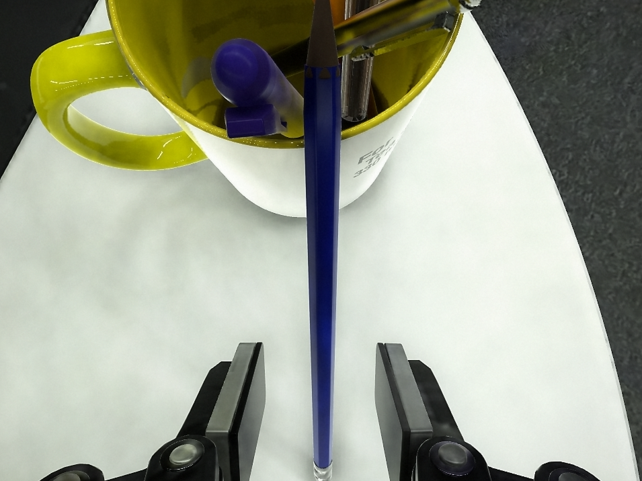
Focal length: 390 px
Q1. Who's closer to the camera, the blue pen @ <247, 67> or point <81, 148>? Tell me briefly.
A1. Looks like the blue pen @ <247, 67>.

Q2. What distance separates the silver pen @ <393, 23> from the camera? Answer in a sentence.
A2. I'd estimate 9.0 cm.

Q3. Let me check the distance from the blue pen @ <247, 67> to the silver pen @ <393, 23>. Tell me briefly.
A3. Roughly 5.8 cm in a straight line.

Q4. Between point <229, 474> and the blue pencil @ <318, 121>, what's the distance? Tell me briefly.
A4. Best guess: 7.3 cm.

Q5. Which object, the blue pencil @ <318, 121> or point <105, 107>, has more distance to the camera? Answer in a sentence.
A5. Point <105, 107> is deeper.

